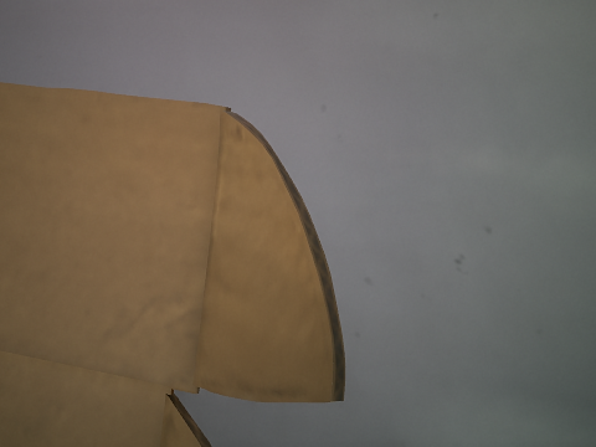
Q1. Length of the straight line joining pixel (x=111, y=409) and pixel (x=517, y=217)? [mm]
A1. The real-world distance between pixel (x=111, y=409) and pixel (x=517, y=217) is approximately 153mm.

Q2. Estimate the true distance between pixel (x=415, y=436) and pixel (x=77, y=314). [mm]
A2. The segment joining pixel (x=415, y=436) and pixel (x=77, y=314) has a length of 125mm.

Q3. Camera distance of pixel (x=517, y=217)? [mm]
A3. From the lens, pixel (x=517, y=217) is about 255mm away.

